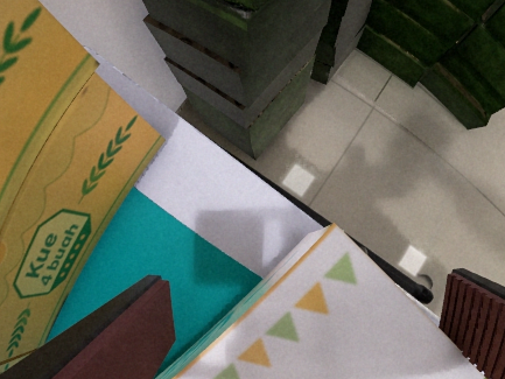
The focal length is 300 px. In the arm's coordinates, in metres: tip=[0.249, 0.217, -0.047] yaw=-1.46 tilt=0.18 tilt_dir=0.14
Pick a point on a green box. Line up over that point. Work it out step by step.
Green box: pixel (252, 134)
Going straight down, the gripper lands at: (300, 279)
Offset right in the image ≈ -0.042 m
Offset up in the image ≈ 0.146 m
Image right, in the arm's axes = (cos(yaw), sin(yaw)) = (cos(-1.46), sin(-1.46)) = (0.111, -0.994)
Image up, in the arm's axes = (-sin(yaw), cos(yaw)) = (0.994, 0.111)
Move = offset right × image right + offset up × image up = -0.042 × (0.111, -0.994) + 0.146 × (0.994, 0.111) = (0.140, 0.058) m
Target = tip + move = (0.249, 0.217) + (0.140, 0.058) = (0.389, 0.275) m
Length of the move = √(0.140² + 0.058²) = 0.152 m
Lined up before moving (within 0.02 m)? 0.152 ≥ 0.02, so no
